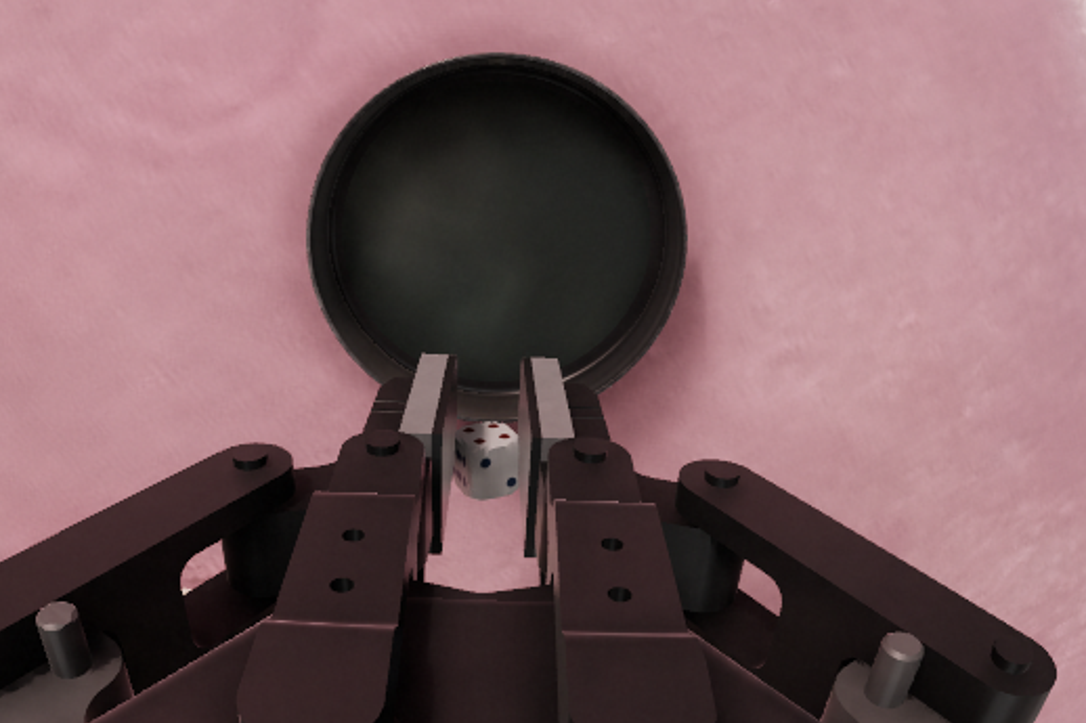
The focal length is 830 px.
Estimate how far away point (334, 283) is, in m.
0.186
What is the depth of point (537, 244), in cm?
18.4
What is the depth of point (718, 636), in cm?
10.9
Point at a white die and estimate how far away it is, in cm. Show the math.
Position in the image: (485, 470)
Endpoints: (486, 421), (486, 500)
Size in the image = 500 - 421 = 79 px
Real size: about 1.6 cm
Distance from the camera = focal length * real size / size in the image = 830 * 1.6 / 79 = 16.8 cm
